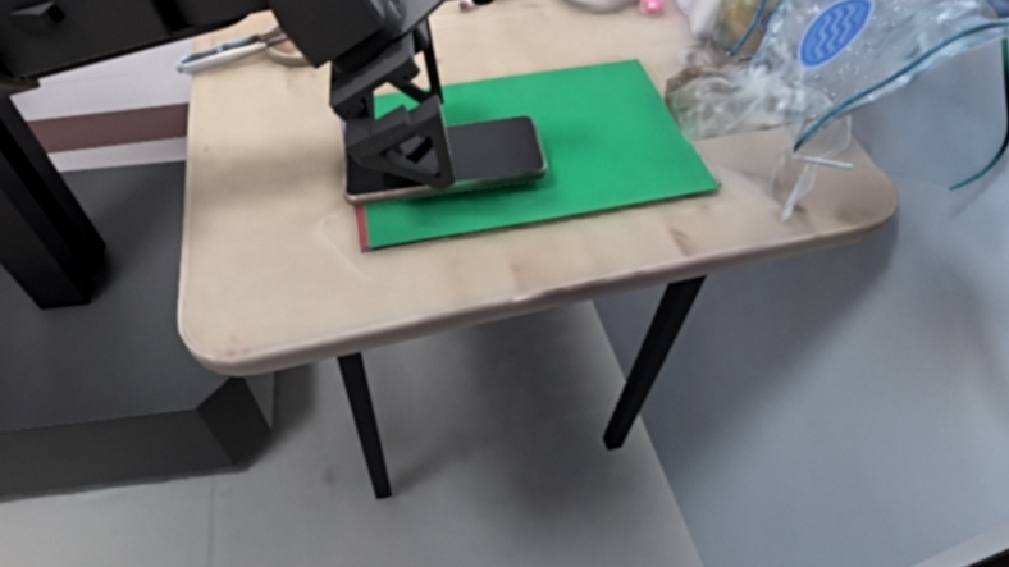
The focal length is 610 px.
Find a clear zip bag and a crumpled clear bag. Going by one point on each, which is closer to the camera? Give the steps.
Clear zip bag: at (943, 54), depth ≈ 36.6 cm
Crumpled clear bag: at (704, 91), depth ≈ 54.1 cm
Compare the depths: 36.6 < 54.1
Closer to the camera: clear zip bag
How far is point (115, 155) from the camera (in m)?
1.672
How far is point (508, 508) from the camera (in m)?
1.072
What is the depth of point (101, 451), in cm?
98.2
